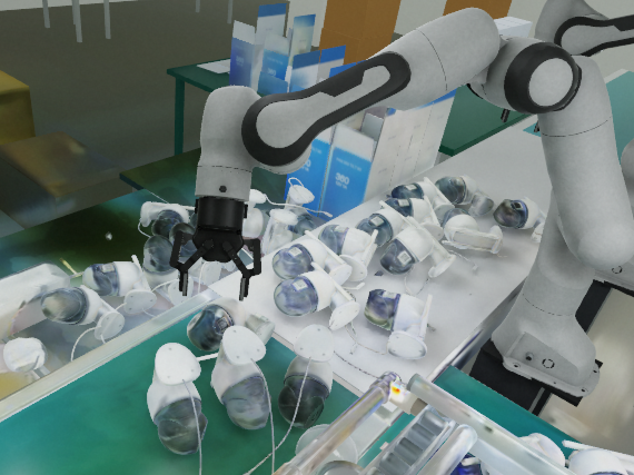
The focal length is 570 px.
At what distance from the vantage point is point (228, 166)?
88.6cm

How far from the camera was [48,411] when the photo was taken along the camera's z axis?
95.4 centimetres

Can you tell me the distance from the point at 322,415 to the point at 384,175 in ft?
3.08

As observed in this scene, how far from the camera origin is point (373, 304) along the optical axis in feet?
4.00

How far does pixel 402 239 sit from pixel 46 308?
2.725ft

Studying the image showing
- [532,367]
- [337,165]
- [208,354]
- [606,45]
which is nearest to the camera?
[208,354]

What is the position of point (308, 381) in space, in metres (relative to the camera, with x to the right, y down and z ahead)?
(-0.015, 0.255, 1.007)

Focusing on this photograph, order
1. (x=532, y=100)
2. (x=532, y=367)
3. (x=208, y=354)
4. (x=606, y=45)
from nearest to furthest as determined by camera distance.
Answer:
1. (x=532, y=100)
2. (x=208, y=354)
3. (x=532, y=367)
4. (x=606, y=45)

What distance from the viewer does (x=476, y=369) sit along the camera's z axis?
129.0 centimetres

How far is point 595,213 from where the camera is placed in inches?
39.67

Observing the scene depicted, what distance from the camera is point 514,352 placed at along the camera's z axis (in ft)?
4.00

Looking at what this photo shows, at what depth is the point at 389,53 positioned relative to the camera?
845 mm

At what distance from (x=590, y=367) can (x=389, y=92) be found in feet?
2.40

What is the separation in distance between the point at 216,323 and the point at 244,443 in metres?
0.24

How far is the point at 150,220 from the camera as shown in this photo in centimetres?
169.7

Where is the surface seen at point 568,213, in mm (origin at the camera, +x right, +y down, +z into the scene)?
(437, -41, 1040)

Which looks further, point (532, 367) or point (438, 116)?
point (438, 116)

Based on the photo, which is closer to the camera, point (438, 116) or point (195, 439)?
point (195, 439)

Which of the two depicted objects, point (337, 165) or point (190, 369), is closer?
point (190, 369)

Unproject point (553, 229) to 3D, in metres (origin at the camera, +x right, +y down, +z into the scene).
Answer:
(0.455, -0.013, 1.151)

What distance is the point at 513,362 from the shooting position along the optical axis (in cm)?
122.0

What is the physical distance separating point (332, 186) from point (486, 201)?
465 millimetres

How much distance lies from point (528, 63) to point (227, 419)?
75.2 centimetres
